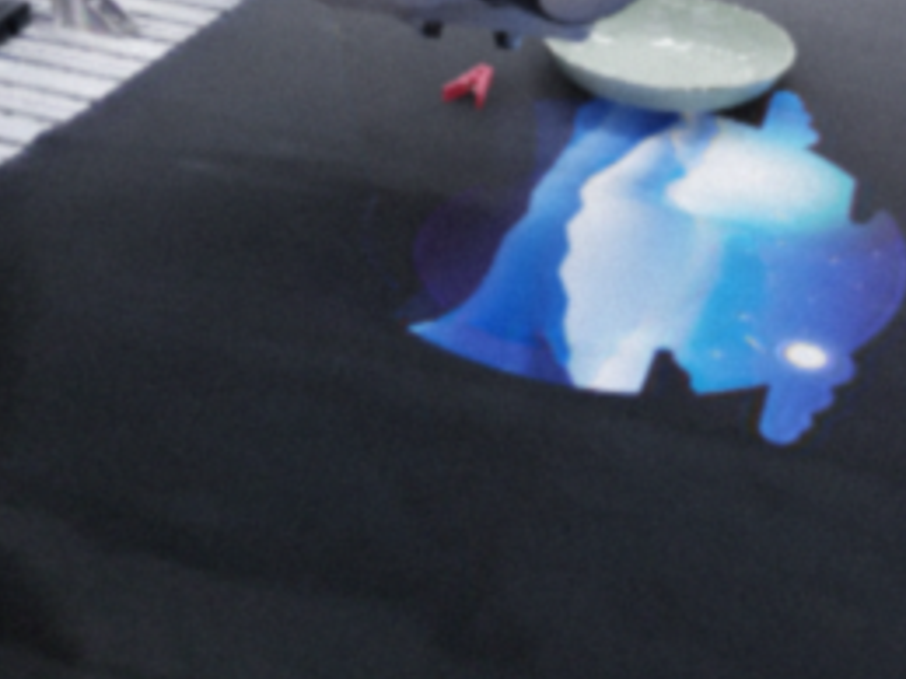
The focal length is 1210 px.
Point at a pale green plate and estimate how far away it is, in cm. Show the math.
Location: (662, 47)
Endpoints: (550, 52), (794, 52)
Size in pixels = 794 - 550 = 244 px
Physical size: about 19.4 cm
Depth = focal length * physical size / size in pixels = 1210 * 19.4 / 244 = 96.2 cm
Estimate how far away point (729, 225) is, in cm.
78.1
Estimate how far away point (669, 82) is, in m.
0.96
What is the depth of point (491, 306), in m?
0.69
